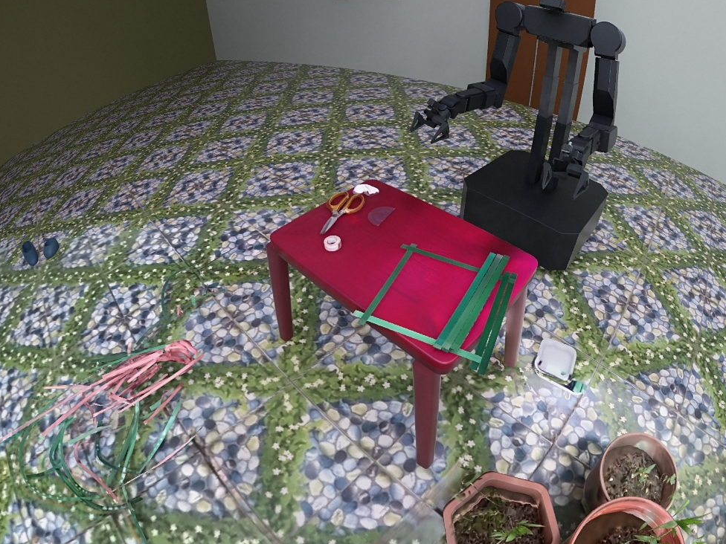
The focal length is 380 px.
Need to know the nearer one: the spot at (x=596, y=195) or the hexagonal terracotta plant pot located at (x=497, y=509). Tell me briefly. The hexagonal terracotta plant pot located at (x=497, y=509) is closer.
Which object, the spot at (x=411, y=219) or the green strip located at (x=505, y=258), has more distance to the camera? Tell me briefly. The spot at (x=411, y=219) is the farther one.
What's the camera's distance to the spot at (x=556, y=132) (cm)? Tell me briefly. About 144 cm from the camera.
Depth reading at the spot at (x=545, y=73) (cm)? Tell me briefly. 133 cm or so.
distance camera the spot at (x=601, y=521)
(in cm) Tell me briefly. Estimated at 68 cm.
